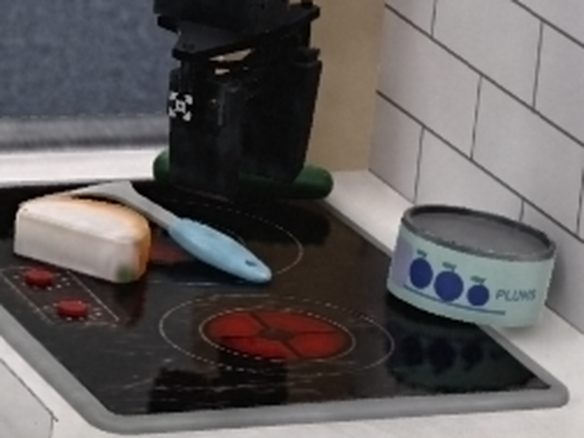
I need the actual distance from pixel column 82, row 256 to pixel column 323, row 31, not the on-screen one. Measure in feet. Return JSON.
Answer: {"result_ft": 0.7}
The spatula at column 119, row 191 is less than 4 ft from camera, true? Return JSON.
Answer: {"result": false}
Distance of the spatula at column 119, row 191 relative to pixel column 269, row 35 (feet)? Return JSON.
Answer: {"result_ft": 0.4}
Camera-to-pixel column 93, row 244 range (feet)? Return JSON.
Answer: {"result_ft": 6.2}
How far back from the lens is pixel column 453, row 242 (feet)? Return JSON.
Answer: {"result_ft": 6.2}
